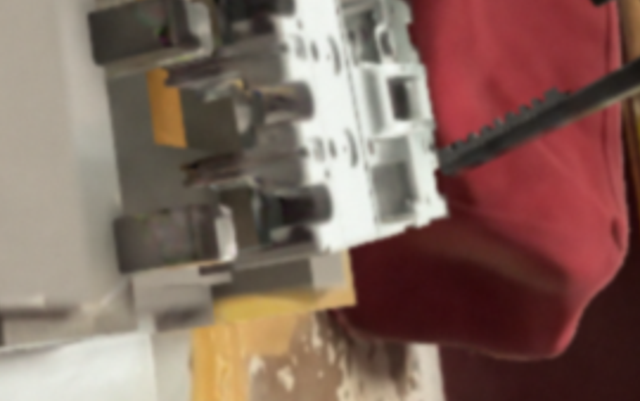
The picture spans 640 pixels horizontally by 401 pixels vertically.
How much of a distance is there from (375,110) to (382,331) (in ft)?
0.785

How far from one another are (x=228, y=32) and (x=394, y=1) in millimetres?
89

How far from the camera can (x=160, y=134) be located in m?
0.447

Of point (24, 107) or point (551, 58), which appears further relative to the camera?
point (551, 58)

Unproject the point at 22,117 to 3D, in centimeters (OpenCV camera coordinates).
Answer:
(-5.9, -1.7, 25.0)

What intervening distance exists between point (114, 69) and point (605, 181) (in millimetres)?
298

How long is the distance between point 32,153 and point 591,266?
308mm

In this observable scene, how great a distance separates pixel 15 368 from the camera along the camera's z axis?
11.98 inches

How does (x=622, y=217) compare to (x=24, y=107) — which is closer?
(x=24, y=107)

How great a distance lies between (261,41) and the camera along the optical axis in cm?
29.4

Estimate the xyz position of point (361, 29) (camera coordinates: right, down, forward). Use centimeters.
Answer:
(1.3, -5.5, 39.9)

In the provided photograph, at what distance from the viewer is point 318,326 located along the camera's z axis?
552mm

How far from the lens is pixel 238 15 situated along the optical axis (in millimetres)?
318

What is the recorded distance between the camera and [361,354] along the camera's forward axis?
59.1 centimetres

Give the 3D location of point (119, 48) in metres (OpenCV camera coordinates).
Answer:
(-0.044, -0.033, 0.274)

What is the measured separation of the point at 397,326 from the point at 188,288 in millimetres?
201

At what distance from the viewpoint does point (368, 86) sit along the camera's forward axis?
1.131ft

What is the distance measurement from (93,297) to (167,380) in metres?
0.145

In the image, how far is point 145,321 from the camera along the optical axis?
13.92 inches

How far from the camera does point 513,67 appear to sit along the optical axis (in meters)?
0.528
